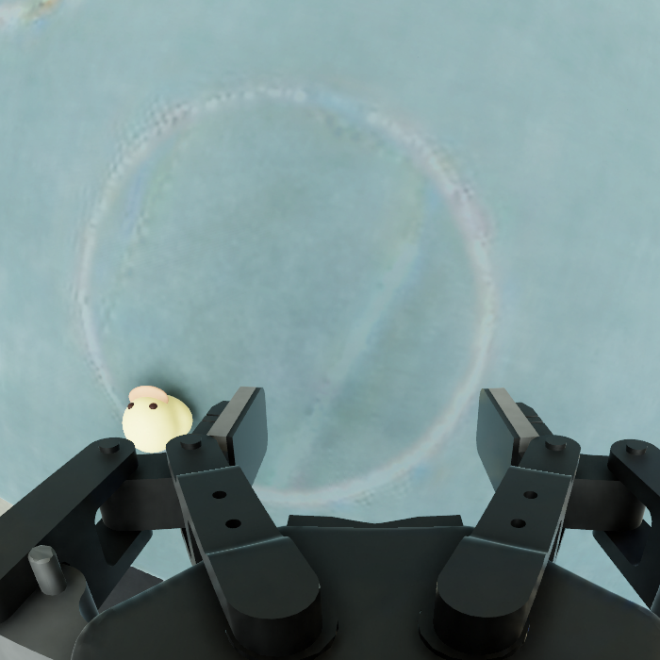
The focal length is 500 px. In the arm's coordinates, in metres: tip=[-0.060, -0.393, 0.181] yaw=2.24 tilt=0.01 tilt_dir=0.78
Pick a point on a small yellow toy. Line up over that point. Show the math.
Small yellow toy: pixel (145, 417)
Going straight down, the gripper lands at: (371, 334)
Error right in the image ≈ -0.109 m
Error up in the image ≈ -0.036 m
Image right, in the arm's axes = (cos(yaw), sin(yaw)) = (cos(2.24), sin(2.24)) = (-0.620, 0.784)
Image up, in the arm's axes = (-sin(yaw), cos(yaw)) = (-0.784, -0.620)
Move = error right · image right + error up · image up = -0.109 · (-0.620, 0.784) + (-0.036) · (-0.784, -0.620) = (0.096, -0.063) m
Goal = tip + move = (-0.060, -0.393) + (0.096, -0.063) = (0.036, -0.456) m
Length of the move = √(0.096² + (-0.063)²) = 0.115 m
Lined up before moving (within 0.02 m)? 0.115 ≥ 0.02, so no
